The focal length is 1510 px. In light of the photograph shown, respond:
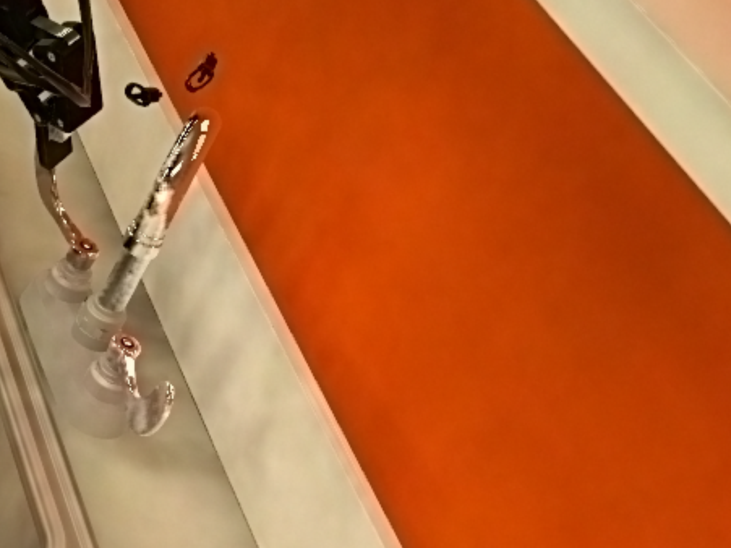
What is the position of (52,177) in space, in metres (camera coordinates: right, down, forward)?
(-0.230, -0.071, 1.095)

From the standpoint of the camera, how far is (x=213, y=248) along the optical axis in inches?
43.51

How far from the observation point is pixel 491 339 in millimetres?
875

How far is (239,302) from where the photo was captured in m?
1.068

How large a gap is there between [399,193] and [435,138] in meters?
0.045

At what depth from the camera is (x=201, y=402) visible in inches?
43.02

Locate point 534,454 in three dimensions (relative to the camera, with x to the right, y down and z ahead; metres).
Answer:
(0.091, 0.099, 0.837)

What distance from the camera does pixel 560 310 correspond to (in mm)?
835

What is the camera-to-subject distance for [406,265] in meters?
0.946

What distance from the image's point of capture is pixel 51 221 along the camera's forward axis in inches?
46.79

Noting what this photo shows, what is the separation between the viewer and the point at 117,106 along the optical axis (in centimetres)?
125.7
